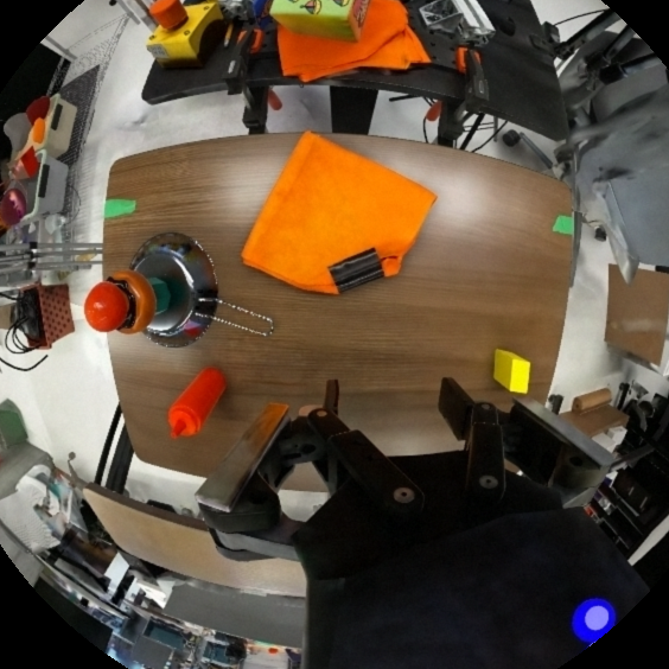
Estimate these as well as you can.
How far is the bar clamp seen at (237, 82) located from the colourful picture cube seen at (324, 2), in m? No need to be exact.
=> 0.12 metres.
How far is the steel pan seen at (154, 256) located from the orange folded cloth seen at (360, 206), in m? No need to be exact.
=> 0.22 metres.
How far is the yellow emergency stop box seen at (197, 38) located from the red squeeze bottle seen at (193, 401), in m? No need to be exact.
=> 0.41 metres.
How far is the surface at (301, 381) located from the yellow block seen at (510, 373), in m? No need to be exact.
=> 0.24 metres.
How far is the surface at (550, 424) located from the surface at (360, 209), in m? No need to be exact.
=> 0.23 metres.
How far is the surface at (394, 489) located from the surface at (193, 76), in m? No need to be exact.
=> 0.44 metres.
